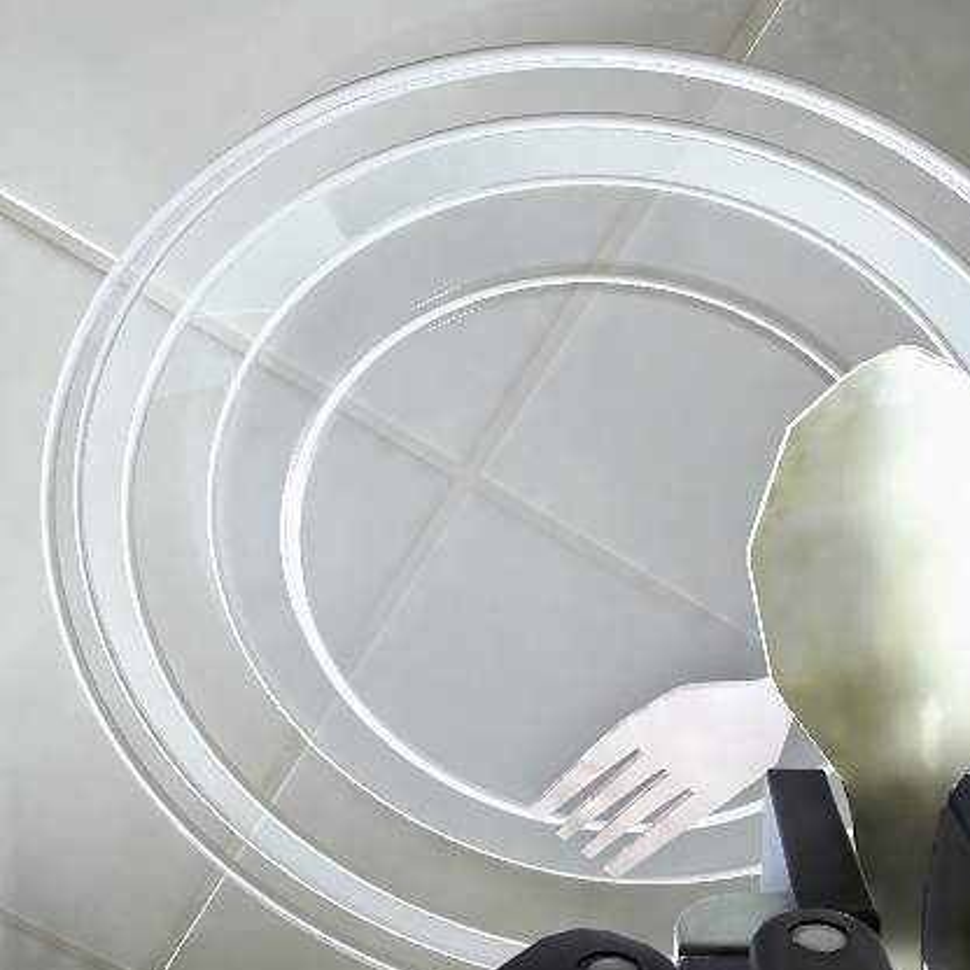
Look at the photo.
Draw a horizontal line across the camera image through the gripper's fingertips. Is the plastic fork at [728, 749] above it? yes
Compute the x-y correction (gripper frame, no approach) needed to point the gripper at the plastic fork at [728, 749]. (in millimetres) left: 10, down: 21
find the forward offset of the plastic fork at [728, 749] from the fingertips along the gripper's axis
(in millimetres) 85
